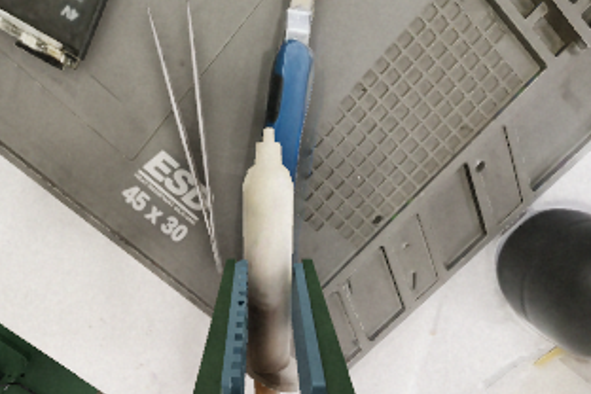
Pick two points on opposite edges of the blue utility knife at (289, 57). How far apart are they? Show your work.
True size ≈ 1.9 cm
Edge pixels: (274, 55), (314, 61)
Size in pixels = sqrt((314 - 274)^2 + (61 - 55)^2) = 40 px
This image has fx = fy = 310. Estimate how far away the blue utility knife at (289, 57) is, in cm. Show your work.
Distance = focal length * true size / size in pixels = 310 * 1.9 / 40 = 14.7 cm
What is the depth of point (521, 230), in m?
0.165
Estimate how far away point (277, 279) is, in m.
0.106
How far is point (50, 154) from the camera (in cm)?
16.1
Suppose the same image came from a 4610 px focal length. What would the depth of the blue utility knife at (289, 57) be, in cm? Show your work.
Distance = focal length * true size / size in pixels = 4610 * 1.9 / 40 = 219.0 cm
